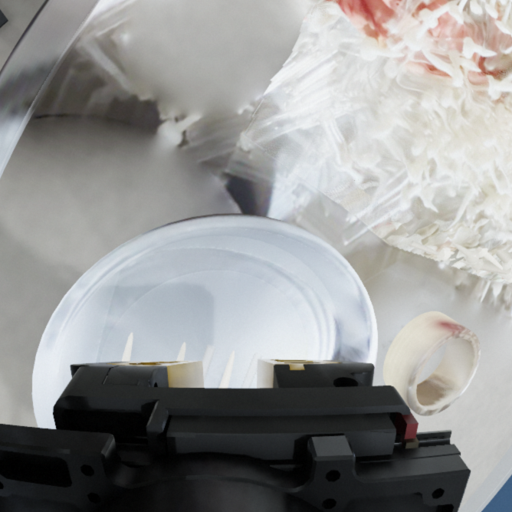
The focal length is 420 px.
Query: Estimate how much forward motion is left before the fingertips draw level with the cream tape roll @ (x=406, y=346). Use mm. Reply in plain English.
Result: The forward distance from the fingertips along the approach axis to the cream tape roll @ (x=406, y=346) is 193 mm.
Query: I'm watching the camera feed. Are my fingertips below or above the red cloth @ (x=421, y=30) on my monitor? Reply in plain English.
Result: In the picture, the fingertips are below the red cloth @ (x=421, y=30).
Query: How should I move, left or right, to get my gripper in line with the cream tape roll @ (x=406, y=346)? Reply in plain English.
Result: The cream tape roll @ (x=406, y=346) is positioned to the gripper's right.
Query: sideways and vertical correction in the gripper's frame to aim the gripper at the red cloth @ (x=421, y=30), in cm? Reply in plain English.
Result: The sideways and vertical offset from the gripper's axis to the red cloth @ (x=421, y=30) is 13.9 cm to the right and 20.8 cm up.
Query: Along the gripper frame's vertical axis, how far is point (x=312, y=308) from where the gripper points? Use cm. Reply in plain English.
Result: The TCP, moving up or down in the end effector's frame to center on point (x=312, y=308), needs to go 1.7 cm down.
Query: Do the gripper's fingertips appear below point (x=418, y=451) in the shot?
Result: No.
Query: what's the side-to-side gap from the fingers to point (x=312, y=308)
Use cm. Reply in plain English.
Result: The arm's lateral step to align the jaws with point (x=312, y=308) is 5.7 cm to the right.
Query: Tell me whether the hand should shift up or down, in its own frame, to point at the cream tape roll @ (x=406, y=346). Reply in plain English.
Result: To aim directly at the cream tape roll @ (x=406, y=346), the end effector must shift, in its own frame, down.
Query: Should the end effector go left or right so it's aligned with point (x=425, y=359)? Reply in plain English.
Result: Aligning the TCP with point (x=425, y=359) requires a shift to the right.
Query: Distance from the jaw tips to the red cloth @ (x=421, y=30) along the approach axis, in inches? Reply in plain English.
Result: In the pointing direction, the distance still to close between the jaws and the red cloth @ (x=421, y=30) is 6.0 in.
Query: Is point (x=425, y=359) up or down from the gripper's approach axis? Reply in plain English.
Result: In the gripper's own frame, the vertical direction toward point (x=425, y=359) is down.
